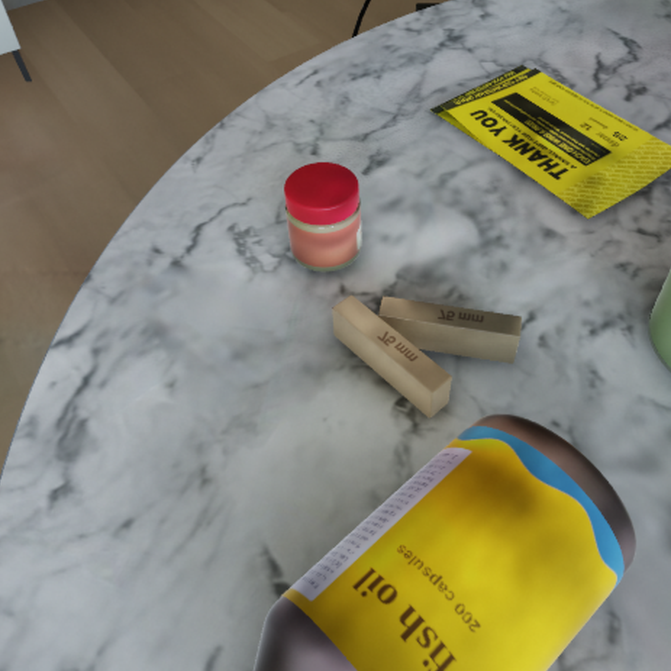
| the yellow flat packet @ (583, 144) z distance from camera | 49.6 cm |
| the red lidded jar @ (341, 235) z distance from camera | 40.6 cm |
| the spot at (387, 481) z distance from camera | 34.3 cm |
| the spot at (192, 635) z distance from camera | 30.4 cm |
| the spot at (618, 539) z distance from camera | 25.6 cm |
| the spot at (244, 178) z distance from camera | 49.0 cm |
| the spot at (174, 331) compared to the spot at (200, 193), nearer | the spot at (174, 331) |
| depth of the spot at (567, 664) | 29.1 cm |
